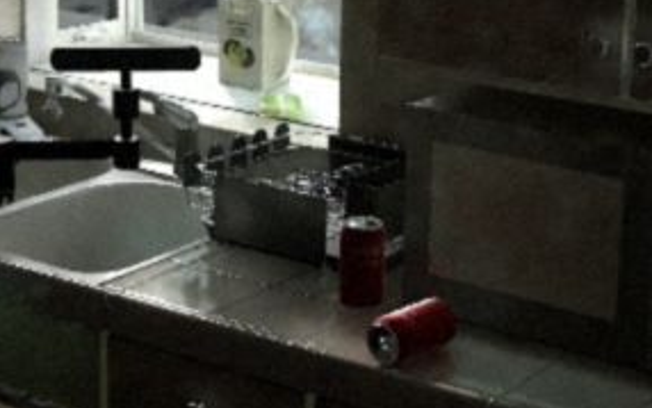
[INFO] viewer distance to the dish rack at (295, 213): 262 cm
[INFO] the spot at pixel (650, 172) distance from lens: 217 cm
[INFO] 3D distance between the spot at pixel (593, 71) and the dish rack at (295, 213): 63 cm
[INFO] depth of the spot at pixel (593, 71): 215 cm
